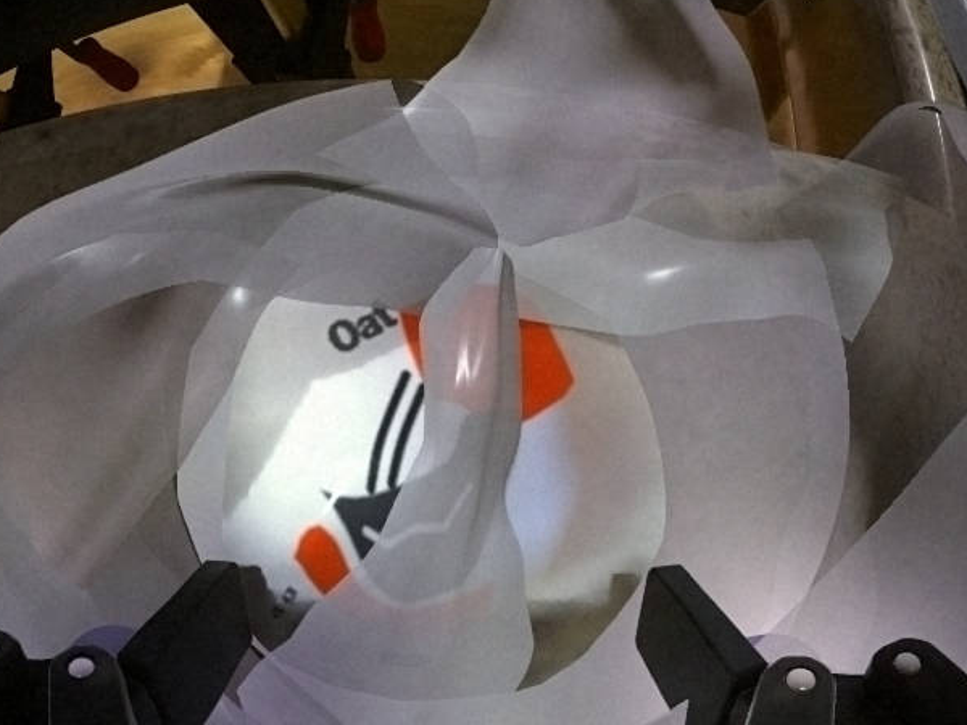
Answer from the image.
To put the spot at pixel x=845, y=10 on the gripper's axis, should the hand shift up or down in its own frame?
Up.
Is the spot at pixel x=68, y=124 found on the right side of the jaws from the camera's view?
No.
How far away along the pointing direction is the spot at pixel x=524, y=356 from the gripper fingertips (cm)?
1.1 cm.
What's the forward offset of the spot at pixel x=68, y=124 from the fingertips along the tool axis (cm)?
3.1 cm.
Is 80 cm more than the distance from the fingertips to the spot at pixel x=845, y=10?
Yes.
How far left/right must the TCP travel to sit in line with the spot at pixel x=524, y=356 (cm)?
1.9 cm to the right.
